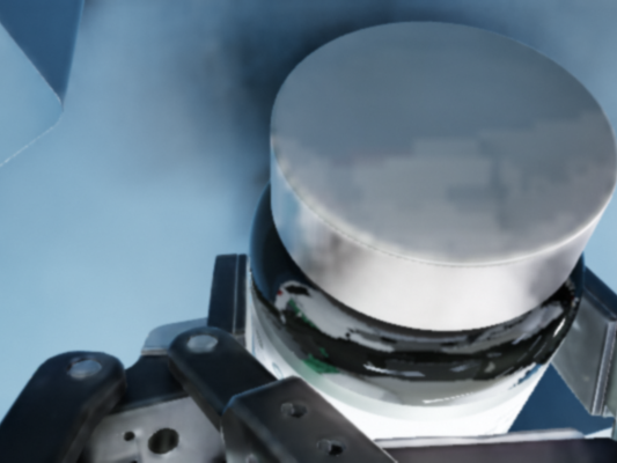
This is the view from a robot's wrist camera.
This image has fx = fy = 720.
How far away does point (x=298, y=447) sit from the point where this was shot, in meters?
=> 0.088
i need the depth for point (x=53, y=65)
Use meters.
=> 0.103
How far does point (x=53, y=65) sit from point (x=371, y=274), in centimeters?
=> 5.5
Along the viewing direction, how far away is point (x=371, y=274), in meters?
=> 0.104
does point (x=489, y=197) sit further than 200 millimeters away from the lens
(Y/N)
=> N
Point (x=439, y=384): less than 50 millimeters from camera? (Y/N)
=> N
